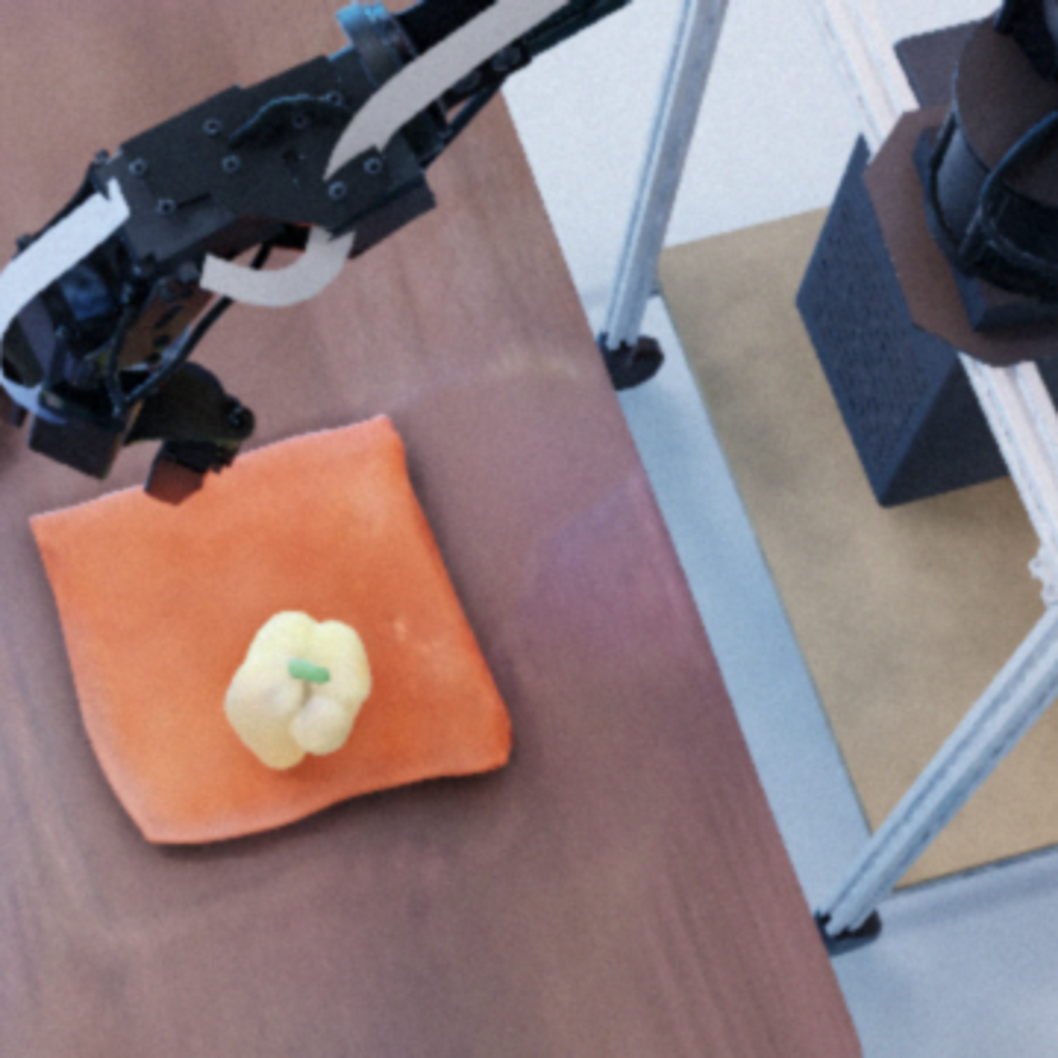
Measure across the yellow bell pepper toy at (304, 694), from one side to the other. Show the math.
Actual size ≈ 4.3 cm
Edges: (244, 664), (352, 718)
Size in pixels = √((352 - 244)² + (718 - 664)²) = 121 px
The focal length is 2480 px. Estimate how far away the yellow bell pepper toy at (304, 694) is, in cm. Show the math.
Distance from the camera = focal length · actual size / size in pixels = 2480 · 4.3 / 121 = 88.1 cm
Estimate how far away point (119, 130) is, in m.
1.045
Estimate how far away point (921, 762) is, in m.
1.504
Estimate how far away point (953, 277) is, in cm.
102.3
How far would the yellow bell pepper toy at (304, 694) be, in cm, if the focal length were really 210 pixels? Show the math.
Distance from the camera = focal length · actual size / size in pixels = 210 · 4.3 / 121 = 7.5 cm
